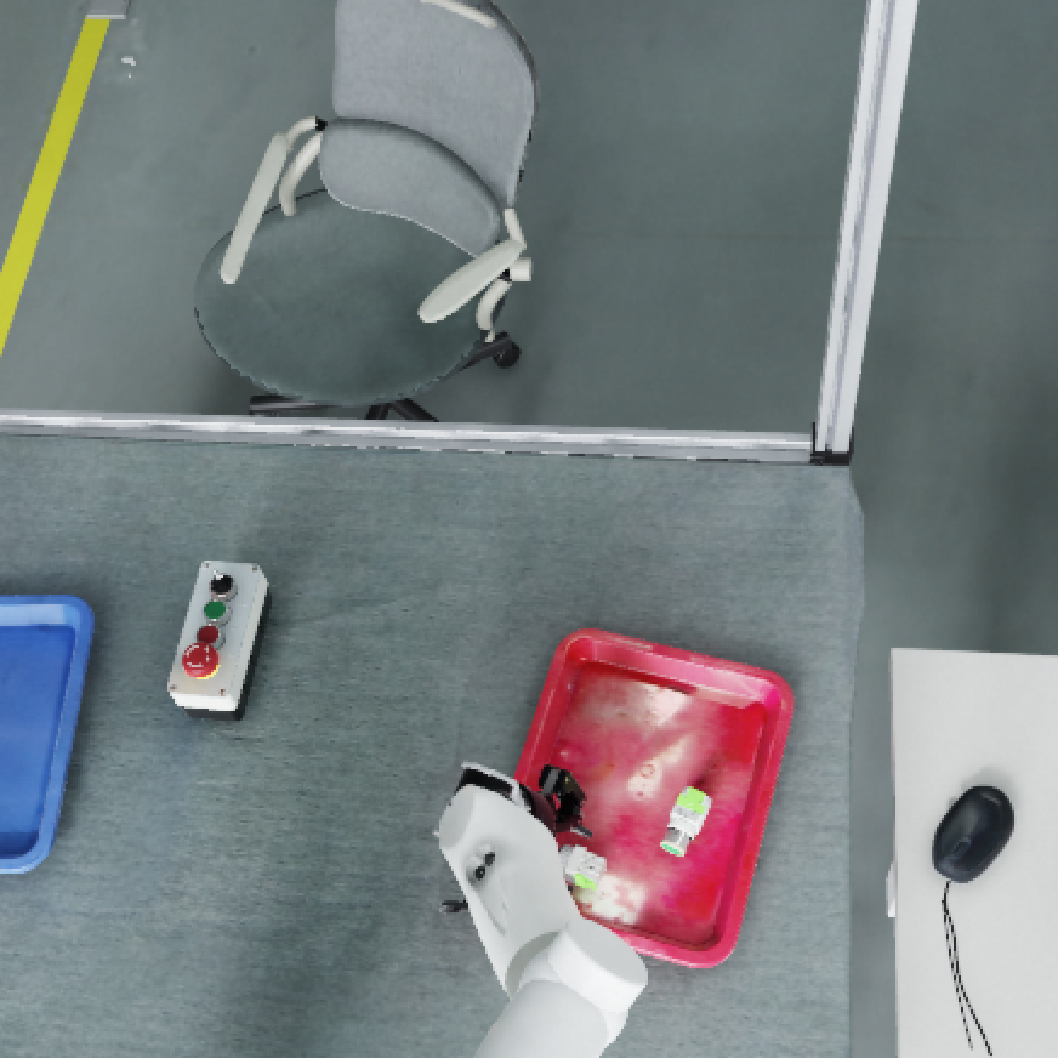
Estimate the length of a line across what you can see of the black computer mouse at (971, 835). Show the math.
Physical size: about 11.3 cm
Endpoints: (944, 877), (1001, 791)
Apparent size = sqrt((1001 - 944)^2 + (877 - 791)^2) = 103 px
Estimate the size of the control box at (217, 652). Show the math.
Physical size: about 17.1 cm
Endpoints: (201, 717), (240, 563)
Apparent size = sqrt((240 - 201)^2 + (717 - 563)^2) = 159 px
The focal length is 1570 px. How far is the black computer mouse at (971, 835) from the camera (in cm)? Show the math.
Distance from the camera = focal length * physical size / apparent size = 1570 * 11.3 / 103 = 172.2 cm
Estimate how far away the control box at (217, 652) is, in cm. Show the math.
Distance from the camera = focal length * physical size / apparent size = 1570 * 17.1 / 159 = 168.8 cm
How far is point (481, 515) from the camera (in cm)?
178.8
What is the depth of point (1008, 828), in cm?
165.0
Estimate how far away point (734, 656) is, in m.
1.670
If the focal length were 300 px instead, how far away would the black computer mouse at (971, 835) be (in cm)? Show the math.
Distance from the camera = focal length * physical size / apparent size = 300 * 11.3 / 103 = 32.9 cm
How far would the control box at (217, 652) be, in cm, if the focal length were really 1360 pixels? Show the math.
Distance from the camera = focal length * physical size / apparent size = 1360 * 17.1 / 159 = 146.3 cm
